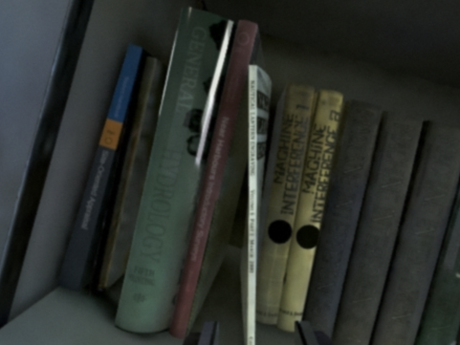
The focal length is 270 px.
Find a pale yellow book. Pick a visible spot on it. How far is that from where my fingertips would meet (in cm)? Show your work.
Where the fingertips would meet: pixel (256, 340), depth ≈ 13.0 cm
Pale yellow book: pixel (303, 236), depth ≈ 28.1 cm
Forward = object depth - fingertip depth = 28.1 - 13.0 = 15.1 cm
Right of the fingertips ≈ 5.3 cm
Down from the fingertips ≈ 0.0 cm
Total distance = √(forward² + right² + down²) = √(15.1² + 5.3² + 0.0²) = 16.0 cm
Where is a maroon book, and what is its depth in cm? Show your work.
Location: (230, 150)
Edge pixels: (188, 332), (257, 25)
Span in the image = √((257 - 188)² + (332 - 25)²) = 315 px
True span ≈ 28.0 cm
Distance = focal length × true span / span in the image = 270 × 28.0 / 315 = 24.0 cm
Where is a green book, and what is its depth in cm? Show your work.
Location: (193, 56)
Edge pixels: (138, 335), (210, 12)
Span in the image = √((210 - 138)² + (335 - 12)²) = 331 px
True span ≈ 26.7 cm
Distance = focal length × true span / span in the image = 270 × 26.7 / 331 = 21.8 cm
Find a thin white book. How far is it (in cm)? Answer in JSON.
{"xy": [258, 110], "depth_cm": 21.4}
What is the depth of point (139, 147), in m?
0.260
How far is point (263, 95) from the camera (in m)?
0.228
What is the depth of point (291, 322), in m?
0.283
